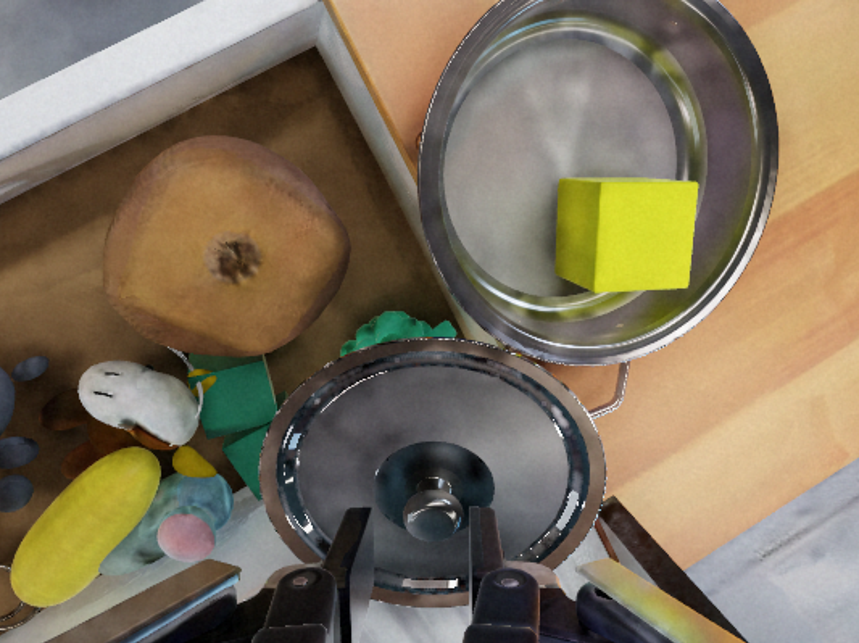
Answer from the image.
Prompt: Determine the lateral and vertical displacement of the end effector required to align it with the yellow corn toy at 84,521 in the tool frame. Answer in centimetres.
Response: 13.3 cm to the left / 2.4 cm down

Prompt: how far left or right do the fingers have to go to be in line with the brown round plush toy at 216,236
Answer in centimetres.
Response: 6.7 cm to the left

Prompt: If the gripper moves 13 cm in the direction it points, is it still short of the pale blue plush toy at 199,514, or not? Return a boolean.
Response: false

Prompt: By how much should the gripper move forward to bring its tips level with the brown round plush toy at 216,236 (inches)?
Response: approximately 1.4 in

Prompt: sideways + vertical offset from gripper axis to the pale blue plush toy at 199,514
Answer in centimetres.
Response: 9.0 cm to the left / 2.2 cm down

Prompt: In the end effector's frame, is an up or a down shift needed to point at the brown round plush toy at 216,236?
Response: up

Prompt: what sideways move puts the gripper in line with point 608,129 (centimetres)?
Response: 5.4 cm to the right

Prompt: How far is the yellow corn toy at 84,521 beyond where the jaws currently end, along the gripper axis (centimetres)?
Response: approximately 6.5 cm

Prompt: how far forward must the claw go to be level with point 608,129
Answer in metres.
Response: approximately 0.026 m

